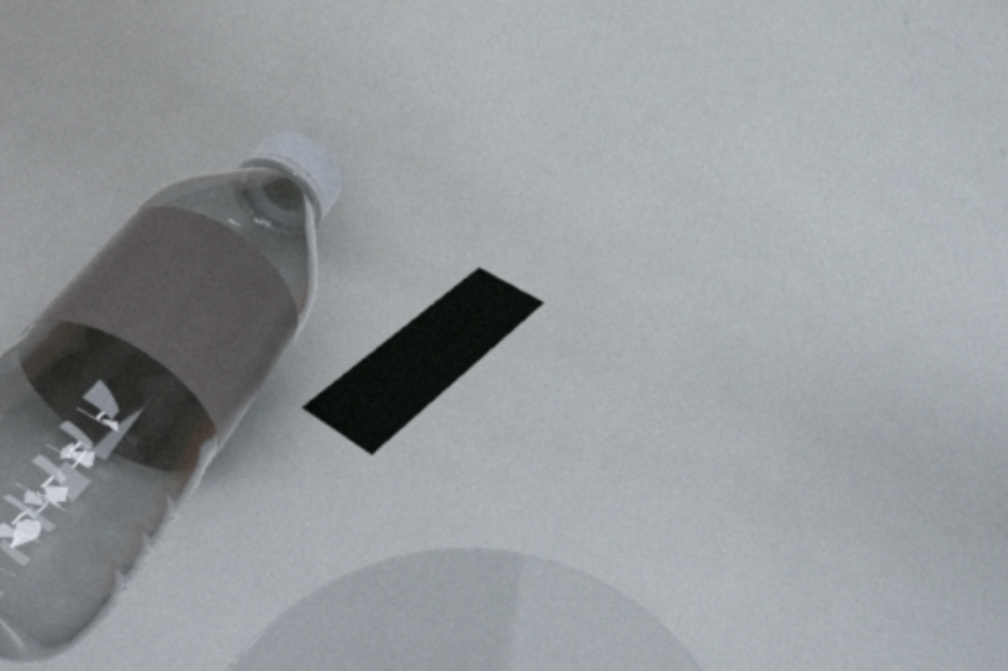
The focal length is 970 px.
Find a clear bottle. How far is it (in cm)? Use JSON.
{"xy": [66, 488], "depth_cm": 21.3}
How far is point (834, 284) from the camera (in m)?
0.347
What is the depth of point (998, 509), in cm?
28.9
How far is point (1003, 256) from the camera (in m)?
0.363
